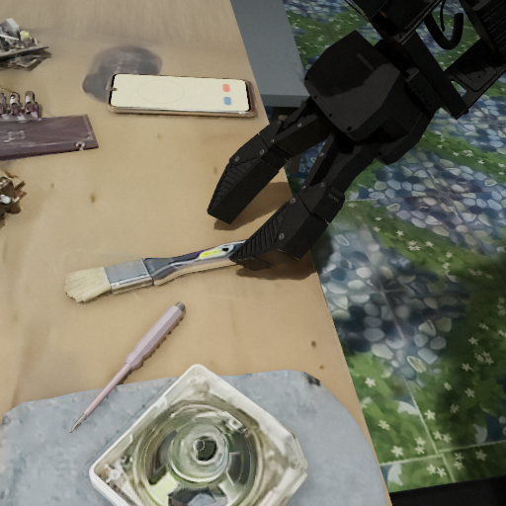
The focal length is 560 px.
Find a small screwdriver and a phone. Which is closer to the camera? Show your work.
Small screwdriver: at (170, 321), depth ≈ 41.7 cm
Phone: at (191, 101), depth ≈ 63.7 cm
Depths: 41.7 < 63.7
Answer: small screwdriver
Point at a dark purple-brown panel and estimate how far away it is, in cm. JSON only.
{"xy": [30, 132], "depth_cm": 57.6}
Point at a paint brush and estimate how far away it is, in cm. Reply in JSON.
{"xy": [125, 272], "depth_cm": 44.9}
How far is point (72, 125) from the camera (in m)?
0.59
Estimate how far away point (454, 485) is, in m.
0.78
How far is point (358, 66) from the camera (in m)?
0.39
